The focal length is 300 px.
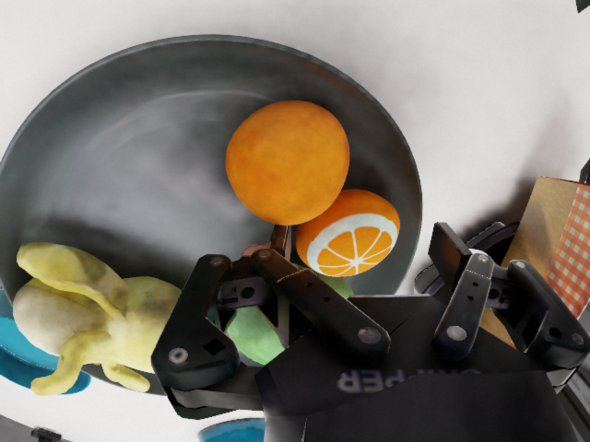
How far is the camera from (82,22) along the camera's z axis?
0.296ft

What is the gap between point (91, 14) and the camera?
9.0cm

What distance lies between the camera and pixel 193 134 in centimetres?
13.4

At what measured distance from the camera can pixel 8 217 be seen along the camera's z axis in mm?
100

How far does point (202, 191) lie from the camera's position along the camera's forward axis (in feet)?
0.50

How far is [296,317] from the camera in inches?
3.94

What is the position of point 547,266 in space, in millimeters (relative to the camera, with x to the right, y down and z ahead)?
(224, 41, 202)

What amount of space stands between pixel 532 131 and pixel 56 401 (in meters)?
0.58

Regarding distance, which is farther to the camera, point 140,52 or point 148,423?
point 148,423

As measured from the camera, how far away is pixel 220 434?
0.33m

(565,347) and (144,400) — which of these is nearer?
(565,347)

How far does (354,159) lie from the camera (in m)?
0.17

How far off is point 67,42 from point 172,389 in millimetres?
146

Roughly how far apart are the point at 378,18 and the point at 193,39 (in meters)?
0.10

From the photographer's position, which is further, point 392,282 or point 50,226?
point 392,282

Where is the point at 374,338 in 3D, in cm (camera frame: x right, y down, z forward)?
(2.0, 3.0, 7.2)

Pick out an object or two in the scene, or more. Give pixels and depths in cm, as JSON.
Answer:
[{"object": "pale yellow toy food", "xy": [104, 330], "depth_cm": 12.2}]

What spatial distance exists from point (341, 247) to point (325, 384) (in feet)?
0.29
